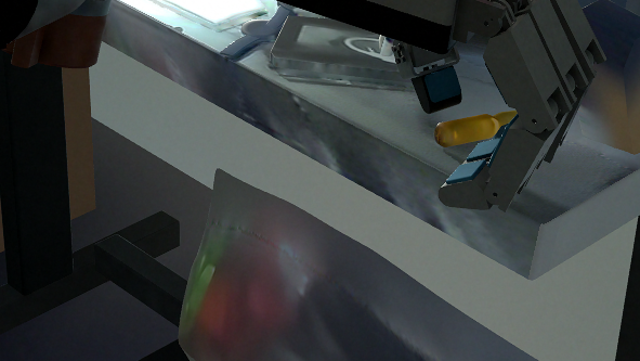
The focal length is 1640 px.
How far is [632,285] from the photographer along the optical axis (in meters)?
1.311

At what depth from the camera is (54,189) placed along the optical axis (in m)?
2.040

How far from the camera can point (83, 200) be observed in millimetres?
2303

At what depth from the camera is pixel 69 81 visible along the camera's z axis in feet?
7.194

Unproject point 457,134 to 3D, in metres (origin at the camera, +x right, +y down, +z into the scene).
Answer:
(0.087, -0.029, 1.033)

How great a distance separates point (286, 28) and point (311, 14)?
3.4 cm

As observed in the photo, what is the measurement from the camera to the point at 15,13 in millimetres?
844

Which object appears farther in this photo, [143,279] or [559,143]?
[143,279]

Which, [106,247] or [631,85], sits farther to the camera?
[106,247]

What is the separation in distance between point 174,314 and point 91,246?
197mm

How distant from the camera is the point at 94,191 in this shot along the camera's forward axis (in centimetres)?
231.1

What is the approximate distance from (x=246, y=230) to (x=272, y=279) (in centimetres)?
5.2

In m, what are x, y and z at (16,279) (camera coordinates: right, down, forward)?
(-0.384, 0.125, 2.077)

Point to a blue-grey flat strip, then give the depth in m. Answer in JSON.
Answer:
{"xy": [263, 34], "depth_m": 1.162}

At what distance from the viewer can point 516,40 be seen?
889mm

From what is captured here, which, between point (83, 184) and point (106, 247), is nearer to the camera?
point (106, 247)

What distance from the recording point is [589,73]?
95.1cm

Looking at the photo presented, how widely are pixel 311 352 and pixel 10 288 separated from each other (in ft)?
3.307
